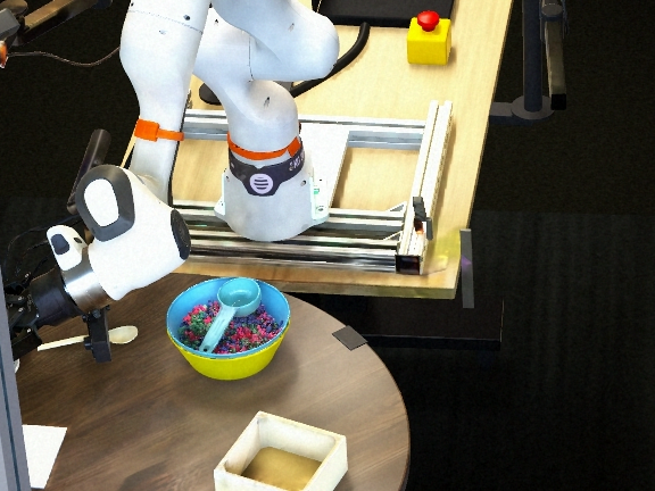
<question>camera to the yellow bowl at (212,371) distance pls
Answer in centimetres.</question>
<answer>Around 384 centimetres</answer>
<question>For the log: distance between the yellow bowl at (212,371) and the emergency stop button at (436,42), in centimetres?</question>
<answer>Around 115 centimetres</answer>
<question>Which is nearer to us in this shot, the blue scoop at (243,302) or the emergency stop button at (436,42)?</question>
<answer>The blue scoop</answer>
<question>Please tell me the depth of pixel (332,416) as seen from the camera. Answer in centimetres.</question>
<answer>Around 380 centimetres</answer>
